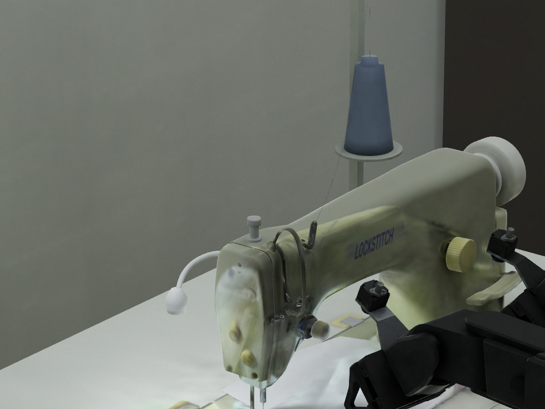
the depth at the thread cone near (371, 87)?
9.2 feet

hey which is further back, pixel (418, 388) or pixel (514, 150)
Pixel (514, 150)

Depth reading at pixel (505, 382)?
7.0 feet

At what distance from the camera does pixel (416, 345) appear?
7.3 feet

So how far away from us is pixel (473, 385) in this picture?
7.2 feet

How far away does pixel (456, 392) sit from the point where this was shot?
8.0 feet

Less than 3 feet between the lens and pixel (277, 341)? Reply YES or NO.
NO

